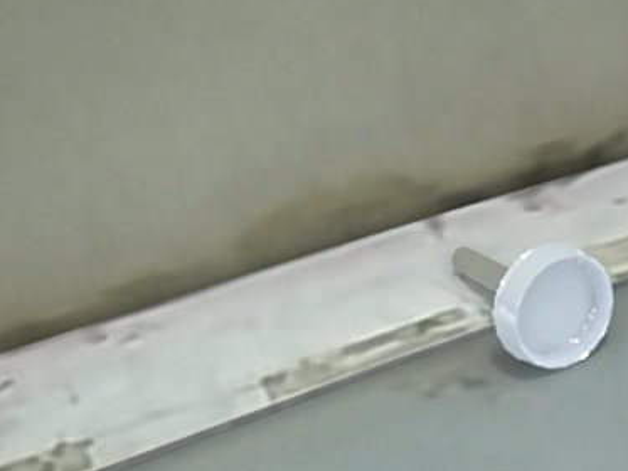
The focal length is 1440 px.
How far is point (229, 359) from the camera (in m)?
0.642
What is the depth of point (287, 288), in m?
0.683
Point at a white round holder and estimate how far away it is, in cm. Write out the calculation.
Position in the image: (544, 288)
Edge pixels: (530, 251), (536, 364)
Apparent span = √((536 - 530)² + (364 - 251)²) = 113 px
Real span ≈ 4.9 cm
Depth = focal length · real span / apparent span = 1440 · 4.9 / 113 = 62.4 cm
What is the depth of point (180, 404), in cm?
61.9
